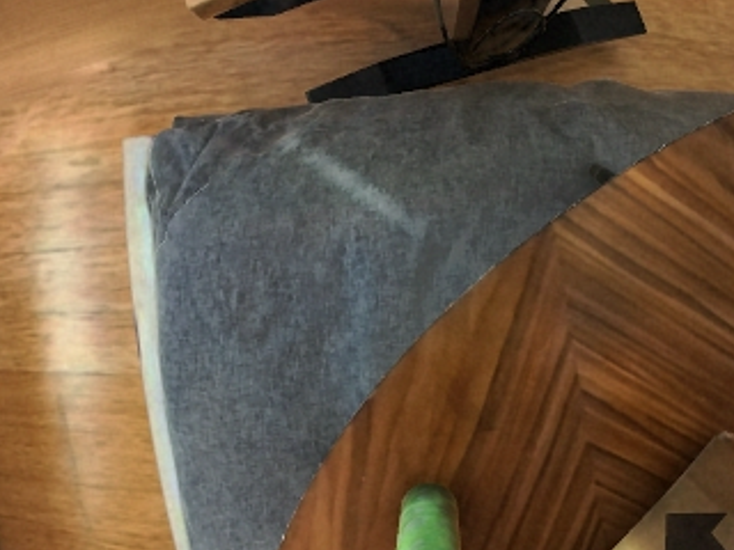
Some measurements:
The direct distance between the spot at pixel (232,278) and the green cylinder @ (423,535) works out to twenty-two inches.
Of the green cylinder @ (423,535) and the spot at pixel (232,278), the more distant from the viewpoint is the spot at pixel (232,278).
The camera sees the spot at pixel (521,177) at a depth of twenty-five inches.
As for the spot at pixel (556,159) and the spot at pixel (345,434), the farther away is the spot at pixel (556,159).
